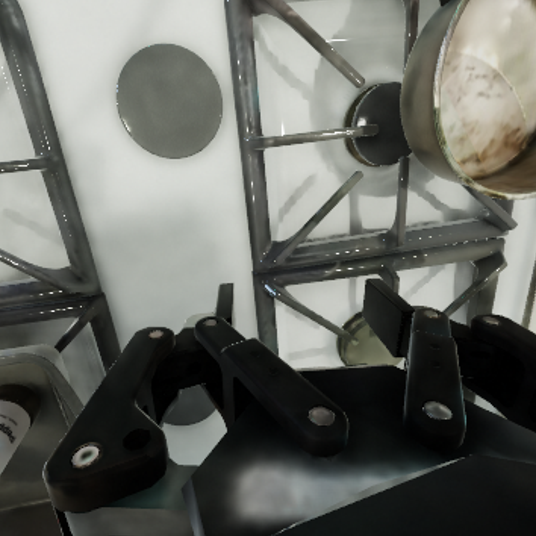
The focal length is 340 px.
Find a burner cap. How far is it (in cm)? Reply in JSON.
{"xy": [167, 109], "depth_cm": 25.8}
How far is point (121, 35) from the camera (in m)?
0.245
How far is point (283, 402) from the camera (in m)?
0.076
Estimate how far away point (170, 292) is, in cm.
32.0
